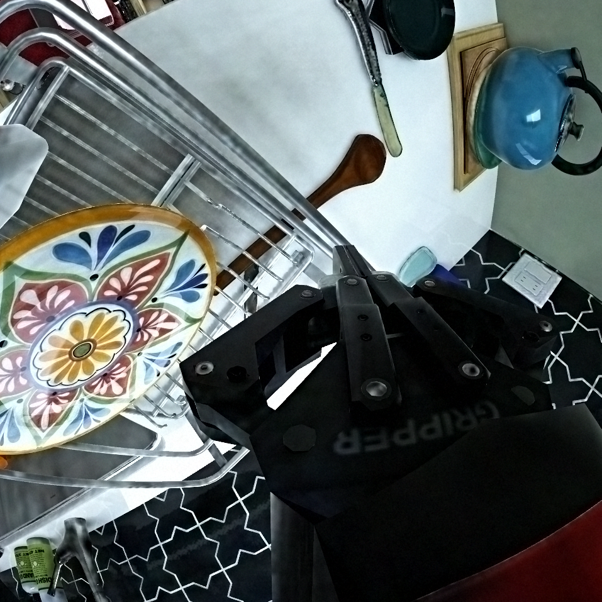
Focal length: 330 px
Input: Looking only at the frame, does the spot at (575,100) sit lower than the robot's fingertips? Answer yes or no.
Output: no
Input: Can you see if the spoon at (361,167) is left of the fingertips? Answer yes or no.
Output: no
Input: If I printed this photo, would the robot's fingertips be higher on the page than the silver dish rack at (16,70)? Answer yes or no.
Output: no
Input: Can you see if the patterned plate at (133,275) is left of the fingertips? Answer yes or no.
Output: yes
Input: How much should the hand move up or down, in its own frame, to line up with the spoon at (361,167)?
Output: 1.6 cm up
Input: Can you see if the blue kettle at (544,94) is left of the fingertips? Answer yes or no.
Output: no
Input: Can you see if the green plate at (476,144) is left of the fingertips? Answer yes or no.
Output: no
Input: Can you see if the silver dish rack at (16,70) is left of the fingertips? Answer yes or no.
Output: yes
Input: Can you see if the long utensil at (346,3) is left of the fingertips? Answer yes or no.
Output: no
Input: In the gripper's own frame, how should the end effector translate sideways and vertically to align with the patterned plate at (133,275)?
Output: 13.4 cm left, then 2.9 cm down
